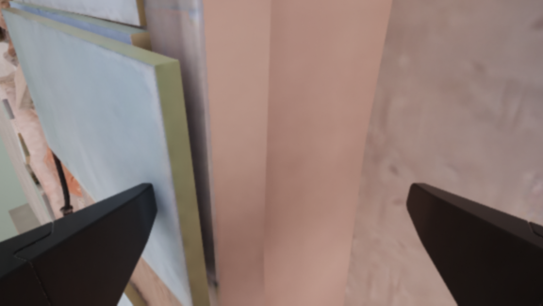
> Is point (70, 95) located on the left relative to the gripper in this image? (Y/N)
Y
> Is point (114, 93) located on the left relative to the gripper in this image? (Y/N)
Y
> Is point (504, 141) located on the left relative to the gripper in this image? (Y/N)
N
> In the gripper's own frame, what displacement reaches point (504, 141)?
12.8 cm right, then 1.8 cm down, then 7.0 cm forward
